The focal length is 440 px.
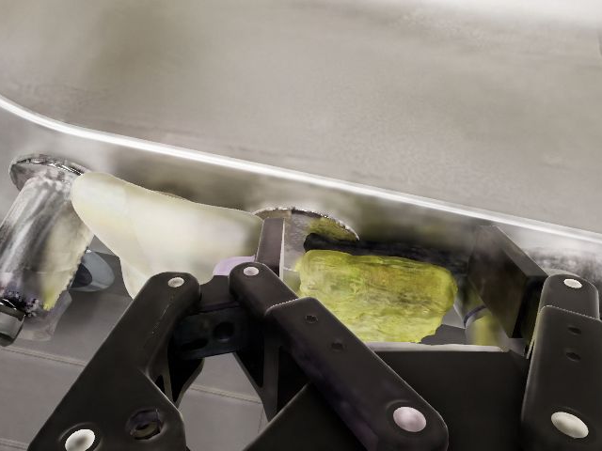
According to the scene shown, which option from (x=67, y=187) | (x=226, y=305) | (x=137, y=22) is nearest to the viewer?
(x=226, y=305)

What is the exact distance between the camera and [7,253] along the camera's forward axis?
0.152 m

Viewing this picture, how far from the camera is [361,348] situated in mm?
83

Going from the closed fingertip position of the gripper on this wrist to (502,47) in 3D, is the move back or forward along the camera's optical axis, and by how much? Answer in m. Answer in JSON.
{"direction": "forward", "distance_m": 0.043}

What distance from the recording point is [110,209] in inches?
5.66

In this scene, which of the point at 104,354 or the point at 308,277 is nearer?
the point at 104,354

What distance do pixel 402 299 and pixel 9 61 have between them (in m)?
0.167

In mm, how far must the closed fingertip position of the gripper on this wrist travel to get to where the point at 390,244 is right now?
14

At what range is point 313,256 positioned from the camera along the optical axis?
0.554 ft

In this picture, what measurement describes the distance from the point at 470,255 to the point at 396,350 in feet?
0.267

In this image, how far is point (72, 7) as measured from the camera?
0.177 meters

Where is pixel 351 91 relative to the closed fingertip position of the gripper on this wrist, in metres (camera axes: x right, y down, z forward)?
(-0.007, -0.059, 0.015)

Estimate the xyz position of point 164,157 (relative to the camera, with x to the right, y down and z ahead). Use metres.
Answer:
(-0.049, -0.024, 0.157)

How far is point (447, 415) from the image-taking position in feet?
0.257

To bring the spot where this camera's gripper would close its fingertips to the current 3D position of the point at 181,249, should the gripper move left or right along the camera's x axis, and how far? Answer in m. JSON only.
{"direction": "left", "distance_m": 0.067}

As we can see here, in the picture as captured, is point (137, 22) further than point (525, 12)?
No

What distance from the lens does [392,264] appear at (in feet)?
0.557

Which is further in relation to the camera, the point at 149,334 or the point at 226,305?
the point at 226,305

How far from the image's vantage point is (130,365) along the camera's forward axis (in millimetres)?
81

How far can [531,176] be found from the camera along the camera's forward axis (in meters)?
0.171

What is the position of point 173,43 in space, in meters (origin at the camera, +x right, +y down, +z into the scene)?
(-0.054, -0.077, 0.185)

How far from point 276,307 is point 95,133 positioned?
0.338 ft

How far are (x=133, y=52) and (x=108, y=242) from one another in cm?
8.2

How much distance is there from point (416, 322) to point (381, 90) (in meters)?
0.098

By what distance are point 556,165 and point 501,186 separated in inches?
1.11

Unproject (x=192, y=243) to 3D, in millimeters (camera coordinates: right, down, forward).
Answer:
(-35, 6, 143)

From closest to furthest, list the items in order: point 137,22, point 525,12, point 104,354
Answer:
point 104,354 → point 137,22 → point 525,12
